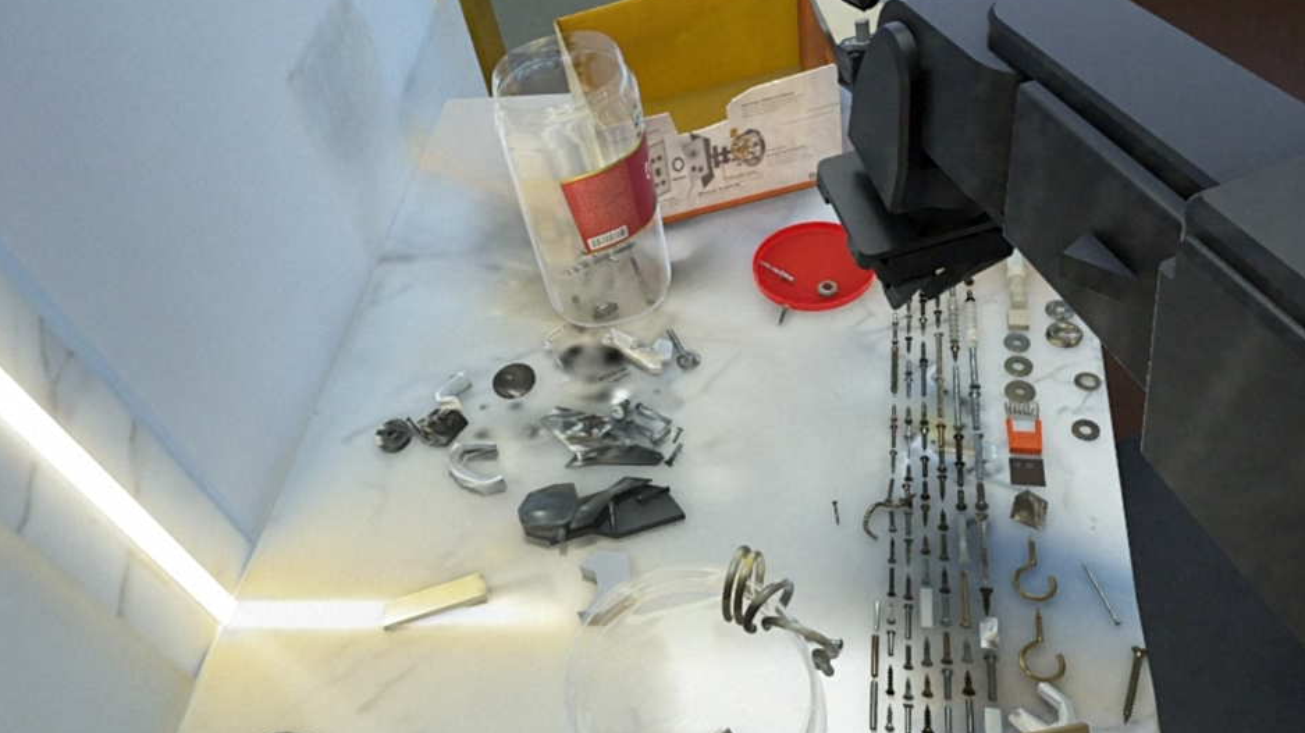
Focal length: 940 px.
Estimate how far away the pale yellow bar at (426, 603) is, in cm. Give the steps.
Real size ≈ 7.6 cm
Opposite edges: (382, 618), (485, 585)
Size in the image = sqrt((485 - 382)^2 + (618 - 585)^2) = 108 px
Distance from the camera = focal length * real size / size in the image = 940 * 7.6 / 108 = 66.1 cm
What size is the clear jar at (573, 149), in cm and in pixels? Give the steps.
Real size ≈ 24.0 cm
Opposite edges: (552, 35), (607, 325)
Size in the image = sqrt((607 - 552)^2 + (325 - 35)^2) = 295 px
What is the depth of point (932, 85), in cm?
37.1
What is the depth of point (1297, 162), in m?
0.208
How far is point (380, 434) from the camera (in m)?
0.779
